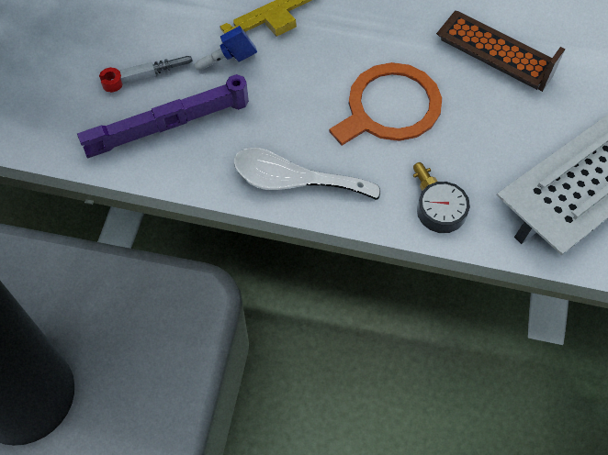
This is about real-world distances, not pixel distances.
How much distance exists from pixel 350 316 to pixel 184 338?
369 mm

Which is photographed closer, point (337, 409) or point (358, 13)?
point (358, 13)

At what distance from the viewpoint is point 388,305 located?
4.391ft

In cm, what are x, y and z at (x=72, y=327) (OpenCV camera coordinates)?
(-30.3, 13.1, 104.6)

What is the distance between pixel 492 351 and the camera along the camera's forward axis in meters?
1.298

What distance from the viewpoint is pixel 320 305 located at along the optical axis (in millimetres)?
1338

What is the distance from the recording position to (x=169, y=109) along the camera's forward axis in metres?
0.743

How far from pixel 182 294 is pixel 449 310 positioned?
1.585 ft

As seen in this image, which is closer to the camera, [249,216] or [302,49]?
[249,216]

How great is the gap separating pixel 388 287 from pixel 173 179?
684mm

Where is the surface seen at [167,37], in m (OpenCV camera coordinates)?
(-0.138, -0.193, 0.817)

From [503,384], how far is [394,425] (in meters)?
0.186

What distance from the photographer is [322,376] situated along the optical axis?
127.9 cm

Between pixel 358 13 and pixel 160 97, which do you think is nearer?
pixel 160 97

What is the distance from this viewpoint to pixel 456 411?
4.102 feet

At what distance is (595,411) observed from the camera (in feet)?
4.100

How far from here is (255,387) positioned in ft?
4.167

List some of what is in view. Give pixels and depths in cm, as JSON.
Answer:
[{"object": "purple bar", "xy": [126, 127], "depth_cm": 73.7}, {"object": "brown tray", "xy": [522, 59], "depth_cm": 78.8}, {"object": "white soup spoon", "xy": [265, 177], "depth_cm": 73.7}, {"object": "perforated tray", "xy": [581, 194], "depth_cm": 70.9}, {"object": "stopcock plug", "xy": [230, 39], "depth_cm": 76.9}, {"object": "gauge", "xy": [444, 207], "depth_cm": 70.9}]
